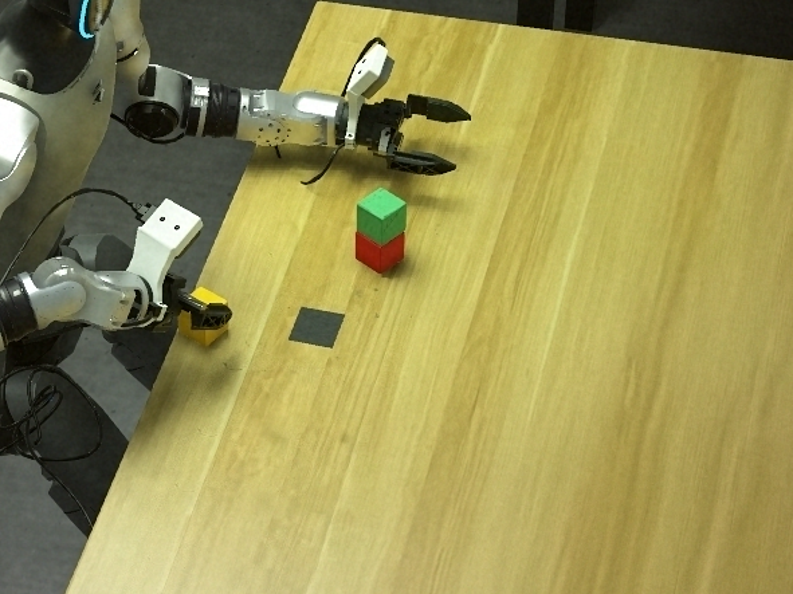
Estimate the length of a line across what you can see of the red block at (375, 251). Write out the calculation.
Real span ≈ 5.4 cm
Opposite edges: (355, 251), (403, 253)
Apparent span = sqrt((403 - 355)^2 + (253 - 251)^2) = 48 px
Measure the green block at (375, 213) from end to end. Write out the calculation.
Real span ≈ 6.2 cm
Opposite edges: (358, 202), (403, 230)
Apparent span = sqrt((403 - 358)^2 + (230 - 202)^2) = 53 px
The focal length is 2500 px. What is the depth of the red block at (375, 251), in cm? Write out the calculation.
Depth = focal length * real span / apparent span = 2500 * 5.4 / 48 = 281.2 cm
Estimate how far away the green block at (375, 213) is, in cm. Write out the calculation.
Depth = focal length * real span / apparent span = 2500 * 6.2 / 53 = 292.5 cm
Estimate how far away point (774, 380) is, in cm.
266.7
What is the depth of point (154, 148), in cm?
422.8
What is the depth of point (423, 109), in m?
2.931
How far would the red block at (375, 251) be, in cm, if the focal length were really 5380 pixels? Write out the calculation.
Depth = focal length * real span / apparent span = 5380 * 5.4 / 48 = 605.3 cm
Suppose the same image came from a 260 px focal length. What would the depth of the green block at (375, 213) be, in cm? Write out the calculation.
Depth = focal length * real span / apparent span = 260 * 6.2 / 53 = 30.4 cm
